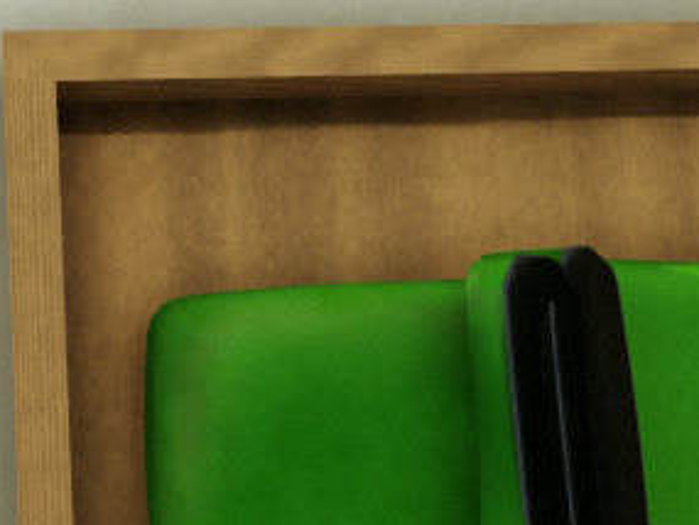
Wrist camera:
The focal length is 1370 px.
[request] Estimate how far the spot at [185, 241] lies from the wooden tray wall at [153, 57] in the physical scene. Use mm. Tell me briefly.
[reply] Looks like 33 mm.
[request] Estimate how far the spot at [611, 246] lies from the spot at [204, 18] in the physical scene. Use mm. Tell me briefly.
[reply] Looks like 82 mm.
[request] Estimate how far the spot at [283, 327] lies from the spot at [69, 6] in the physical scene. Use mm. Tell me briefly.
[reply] Looks like 68 mm.
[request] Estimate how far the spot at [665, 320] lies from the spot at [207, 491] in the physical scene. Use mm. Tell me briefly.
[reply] Looks like 82 mm.
